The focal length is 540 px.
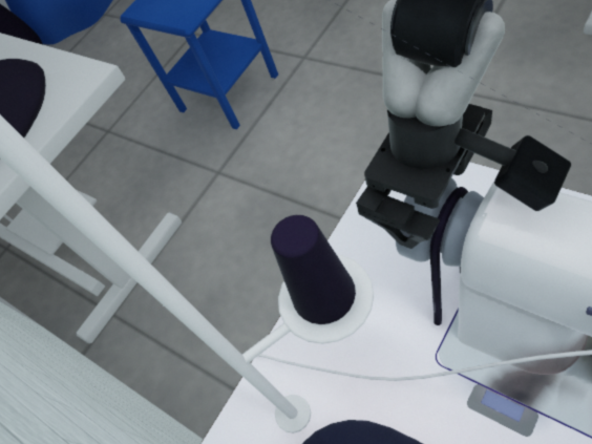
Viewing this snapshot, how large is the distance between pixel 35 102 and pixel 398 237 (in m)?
0.890

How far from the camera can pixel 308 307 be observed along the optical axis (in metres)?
0.458

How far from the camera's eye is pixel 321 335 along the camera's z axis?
47.7 cm

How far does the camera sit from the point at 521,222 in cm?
46.3

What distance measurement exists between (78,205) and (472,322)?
0.443m

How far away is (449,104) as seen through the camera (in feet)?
1.265

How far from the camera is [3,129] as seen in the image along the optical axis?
231mm

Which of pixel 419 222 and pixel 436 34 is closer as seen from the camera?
pixel 436 34

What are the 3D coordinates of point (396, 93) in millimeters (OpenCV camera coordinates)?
(74, -94, 400)

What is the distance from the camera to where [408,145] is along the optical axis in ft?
1.378

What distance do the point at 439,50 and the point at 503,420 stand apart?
0.412 m

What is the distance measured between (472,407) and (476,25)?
16.42 inches

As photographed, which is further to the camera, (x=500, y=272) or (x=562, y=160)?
(x=500, y=272)

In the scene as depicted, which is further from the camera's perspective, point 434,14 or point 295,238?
point 295,238

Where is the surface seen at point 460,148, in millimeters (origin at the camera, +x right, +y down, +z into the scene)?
(133, -60, 442)

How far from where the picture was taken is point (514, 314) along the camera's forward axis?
516 mm

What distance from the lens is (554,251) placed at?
1.454 feet

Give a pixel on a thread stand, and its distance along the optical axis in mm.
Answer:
(132, 263), 323 mm
